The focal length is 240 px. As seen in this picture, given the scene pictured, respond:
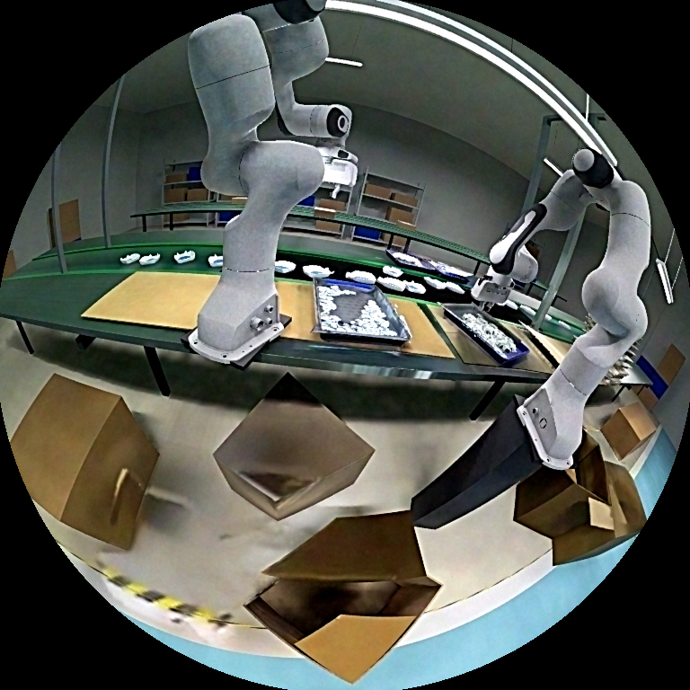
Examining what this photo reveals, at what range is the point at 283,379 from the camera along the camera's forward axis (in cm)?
95.4

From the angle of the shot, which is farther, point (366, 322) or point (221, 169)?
point (366, 322)

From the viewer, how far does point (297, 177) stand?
0.300 meters

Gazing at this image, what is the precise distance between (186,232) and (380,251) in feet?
4.308

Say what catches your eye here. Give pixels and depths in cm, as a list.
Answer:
- tan panel (471,356): 62.5 cm
- blue tray (519,351): 72.9 cm
- carton (369,611): 48.6 cm

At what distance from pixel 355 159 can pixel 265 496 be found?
3.298ft

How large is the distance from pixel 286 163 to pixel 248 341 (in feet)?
1.092

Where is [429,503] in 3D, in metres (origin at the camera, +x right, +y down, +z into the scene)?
(0.323, 0.609, 0.747)

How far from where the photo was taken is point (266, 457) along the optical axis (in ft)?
2.183

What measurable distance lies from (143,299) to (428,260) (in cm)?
154.8

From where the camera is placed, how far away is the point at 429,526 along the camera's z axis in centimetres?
78.6

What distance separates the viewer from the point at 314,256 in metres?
1.107

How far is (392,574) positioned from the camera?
0.429 meters

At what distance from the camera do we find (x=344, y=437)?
79.0 cm

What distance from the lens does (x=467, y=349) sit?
2.133 feet

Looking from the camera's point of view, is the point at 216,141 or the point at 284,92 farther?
the point at 284,92

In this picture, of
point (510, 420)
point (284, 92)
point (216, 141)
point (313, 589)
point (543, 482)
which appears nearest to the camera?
point (216, 141)

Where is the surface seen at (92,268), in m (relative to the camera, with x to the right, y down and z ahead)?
(-1.234, -0.375, 0.661)
